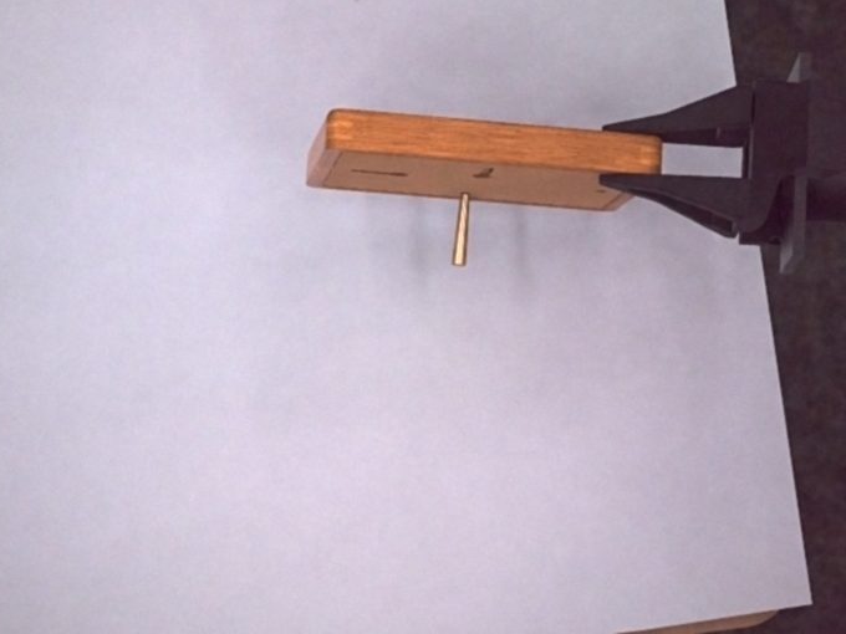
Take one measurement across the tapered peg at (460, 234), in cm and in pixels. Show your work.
Real size: about 4.0 cm
Opposite edges: (458, 266), (463, 194)
Apparent size = sqrt((463 - 458)^2 + (266 - 194)^2) = 72 px
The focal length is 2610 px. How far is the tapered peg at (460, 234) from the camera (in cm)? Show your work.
Distance from the camera = focal length * real size / apparent size = 2610 * 4.0 / 72 = 145.0 cm
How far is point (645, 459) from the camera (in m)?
1.47
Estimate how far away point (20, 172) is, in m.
1.48
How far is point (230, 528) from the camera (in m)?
1.47
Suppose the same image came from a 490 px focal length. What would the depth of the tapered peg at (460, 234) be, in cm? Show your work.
Distance from the camera = focal length * real size / apparent size = 490 * 4.0 / 72 = 27.2 cm
